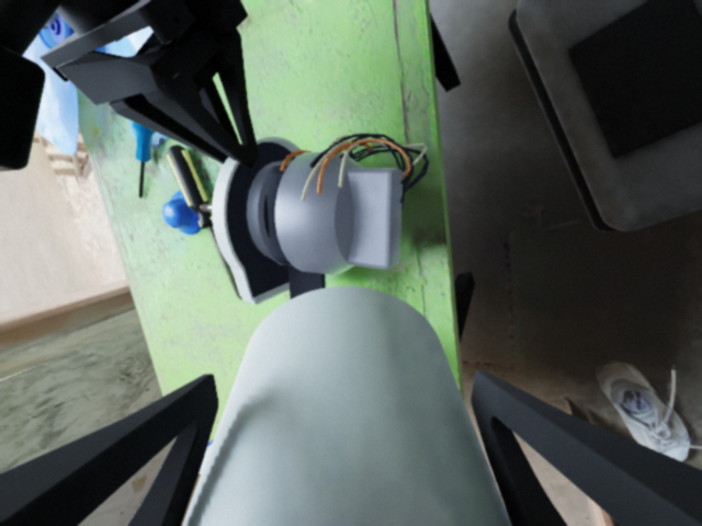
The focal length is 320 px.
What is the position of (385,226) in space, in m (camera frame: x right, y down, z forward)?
(0.023, -0.024, 0.208)

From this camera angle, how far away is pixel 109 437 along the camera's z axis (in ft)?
0.214

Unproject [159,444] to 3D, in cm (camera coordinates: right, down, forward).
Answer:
(-4.6, 4.4, 7.7)

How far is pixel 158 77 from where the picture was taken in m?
0.150

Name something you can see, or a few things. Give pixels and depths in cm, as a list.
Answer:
- blue handled screwdriver (140, 147): 37.8 cm

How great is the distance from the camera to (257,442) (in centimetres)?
9.2

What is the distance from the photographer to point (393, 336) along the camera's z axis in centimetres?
13.2

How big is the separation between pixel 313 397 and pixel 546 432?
2.48 inches

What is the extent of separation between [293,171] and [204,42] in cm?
8.1

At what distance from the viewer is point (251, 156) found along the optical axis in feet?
0.745

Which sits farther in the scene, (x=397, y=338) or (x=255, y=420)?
(x=397, y=338)

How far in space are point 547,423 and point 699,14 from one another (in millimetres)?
716

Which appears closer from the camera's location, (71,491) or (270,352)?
(71,491)

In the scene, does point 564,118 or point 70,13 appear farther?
point 564,118

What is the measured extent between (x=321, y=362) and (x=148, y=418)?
54 mm

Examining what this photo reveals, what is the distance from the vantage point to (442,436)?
0.095 m

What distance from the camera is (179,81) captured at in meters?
0.158

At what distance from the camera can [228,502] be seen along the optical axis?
3.14 inches
